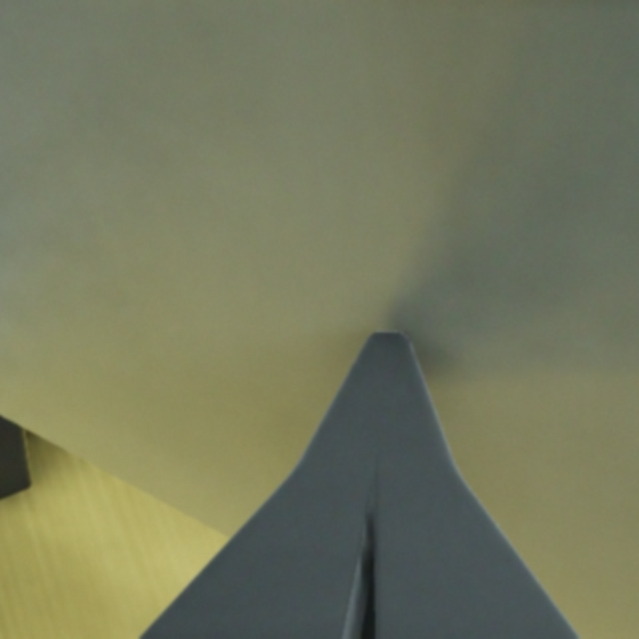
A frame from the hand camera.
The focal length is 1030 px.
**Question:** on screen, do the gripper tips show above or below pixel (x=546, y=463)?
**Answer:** above

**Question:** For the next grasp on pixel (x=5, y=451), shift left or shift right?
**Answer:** left

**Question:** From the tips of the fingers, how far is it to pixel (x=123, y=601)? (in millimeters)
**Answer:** 263 mm

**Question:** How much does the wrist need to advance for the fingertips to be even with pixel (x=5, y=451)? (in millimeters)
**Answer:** 132 mm

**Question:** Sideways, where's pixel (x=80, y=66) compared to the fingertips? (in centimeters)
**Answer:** 3.4 cm left

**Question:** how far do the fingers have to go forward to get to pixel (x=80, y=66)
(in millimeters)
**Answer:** 12 mm

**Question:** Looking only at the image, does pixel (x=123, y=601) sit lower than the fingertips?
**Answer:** yes

